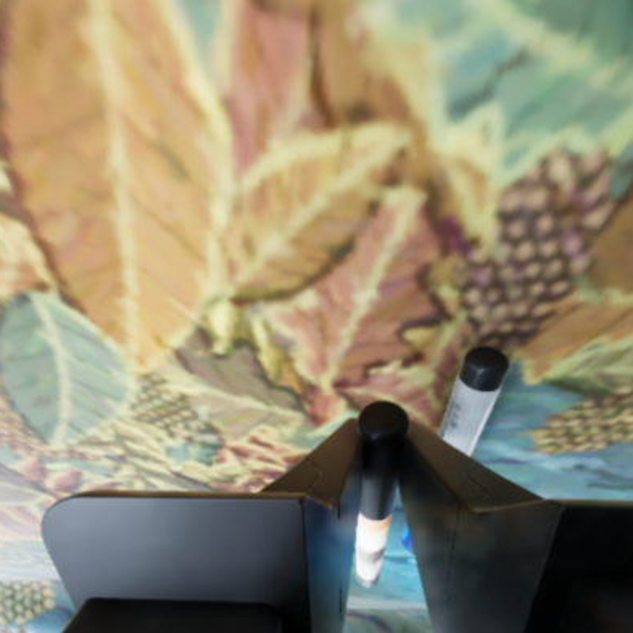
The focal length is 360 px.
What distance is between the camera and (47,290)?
118 millimetres

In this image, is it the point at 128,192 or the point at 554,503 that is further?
the point at 128,192

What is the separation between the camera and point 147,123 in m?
0.09

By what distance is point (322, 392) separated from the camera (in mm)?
129

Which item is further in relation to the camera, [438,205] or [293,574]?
[438,205]

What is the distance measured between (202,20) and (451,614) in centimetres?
11.7

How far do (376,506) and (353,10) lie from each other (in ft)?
0.37

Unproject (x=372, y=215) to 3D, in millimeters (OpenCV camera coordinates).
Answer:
(15, -20, 98)

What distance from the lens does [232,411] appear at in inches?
5.44

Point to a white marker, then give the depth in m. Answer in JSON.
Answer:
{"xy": [484, 382], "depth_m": 0.104}

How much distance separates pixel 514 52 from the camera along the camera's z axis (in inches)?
3.20

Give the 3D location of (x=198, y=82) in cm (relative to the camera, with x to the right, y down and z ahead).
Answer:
(-2.2, -4.1, 8.9)

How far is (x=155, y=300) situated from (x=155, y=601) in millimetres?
92

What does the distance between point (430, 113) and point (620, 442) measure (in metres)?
0.14

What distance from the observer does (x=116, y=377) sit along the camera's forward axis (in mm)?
134

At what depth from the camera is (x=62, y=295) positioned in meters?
0.12

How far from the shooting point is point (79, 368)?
0.13 m
